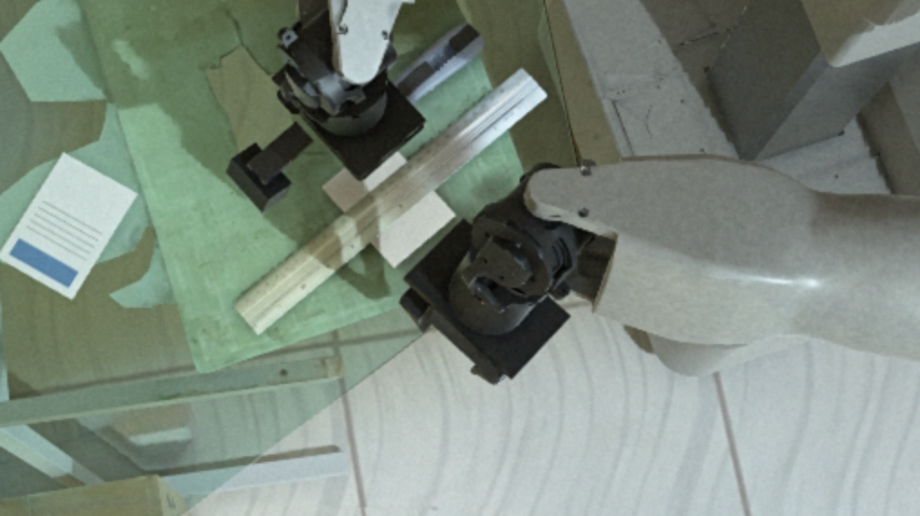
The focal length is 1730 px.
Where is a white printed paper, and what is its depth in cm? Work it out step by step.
Location: (75, 212)
Opposite edges: (34, 278), (99, 173)
Apparent size = √((99 - 34)² + (278 - 173)²) = 123 px
True size ≈ 9.9 cm
Depth = focal length × true size / apparent size = 1730 × 9.9 / 123 = 139.2 cm
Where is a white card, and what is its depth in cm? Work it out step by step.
Location: (410, 234)
Opposite edges: (382, 255), (443, 202)
Apparent size = √((443 - 382)² + (255 - 202)²) = 81 px
True size ≈ 6.6 cm
Depth = focal length × true size / apparent size = 1730 × 6.6 / 81 = 141.0 cm
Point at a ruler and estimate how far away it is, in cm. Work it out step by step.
Location: (419, 180)
Opposite edges: (244, 320), (534, 81)
Apparent size = √((534 - 244)² + (320 - 81)²) = 376 px
True size ≈ 30.5 cm
Depth = focal length × true size / apparent size = 1730 × 30.5 / 376 = 140.3 cm
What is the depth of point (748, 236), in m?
1.046
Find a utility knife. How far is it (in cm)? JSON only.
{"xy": [466, 49], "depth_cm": 141.1}
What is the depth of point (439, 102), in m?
1.411
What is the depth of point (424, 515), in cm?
205.9
